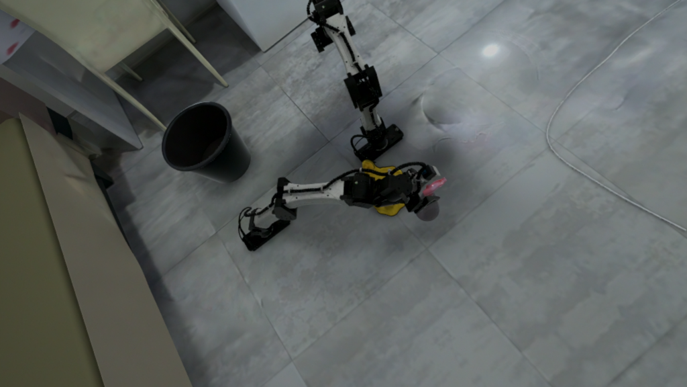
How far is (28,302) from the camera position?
1011mm

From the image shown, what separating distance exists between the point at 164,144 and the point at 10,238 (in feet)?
1.821

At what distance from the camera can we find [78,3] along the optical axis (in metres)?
1.211

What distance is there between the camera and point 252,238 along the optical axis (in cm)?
138.4

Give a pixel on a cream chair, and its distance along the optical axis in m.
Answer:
(69, 20), 1.238 m

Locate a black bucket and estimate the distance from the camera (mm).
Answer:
(203, 138), 1540 mm

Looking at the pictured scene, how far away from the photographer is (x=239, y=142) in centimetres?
143.9

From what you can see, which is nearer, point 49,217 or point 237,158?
point 49,217

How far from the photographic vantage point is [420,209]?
99.6 centimetres

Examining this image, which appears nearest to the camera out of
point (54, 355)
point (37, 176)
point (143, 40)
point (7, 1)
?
point (54, 355)

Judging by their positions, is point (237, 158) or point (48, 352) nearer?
point (48, 352)

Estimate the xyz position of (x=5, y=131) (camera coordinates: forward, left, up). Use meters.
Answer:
(1.328, 1.274, 0.234)

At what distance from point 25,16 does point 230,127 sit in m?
0.708

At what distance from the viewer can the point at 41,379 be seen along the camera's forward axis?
2.985 ft

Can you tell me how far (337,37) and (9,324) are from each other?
1.227m

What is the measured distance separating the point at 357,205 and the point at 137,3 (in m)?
1.162

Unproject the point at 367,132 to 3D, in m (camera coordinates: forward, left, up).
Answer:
(1.268, -0.088, 0.220)

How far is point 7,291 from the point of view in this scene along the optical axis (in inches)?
41.13

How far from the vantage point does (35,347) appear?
950 millimetres
